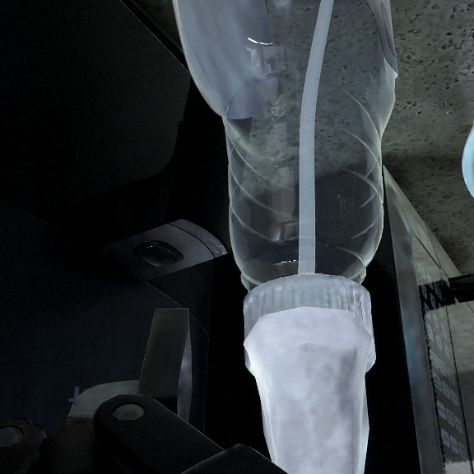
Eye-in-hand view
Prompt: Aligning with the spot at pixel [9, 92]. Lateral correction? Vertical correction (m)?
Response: left 0.120 m; up 0.034 m

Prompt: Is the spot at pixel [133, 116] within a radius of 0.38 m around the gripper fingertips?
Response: yes

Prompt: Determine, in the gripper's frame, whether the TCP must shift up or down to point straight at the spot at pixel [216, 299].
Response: down

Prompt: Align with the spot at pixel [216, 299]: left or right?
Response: left

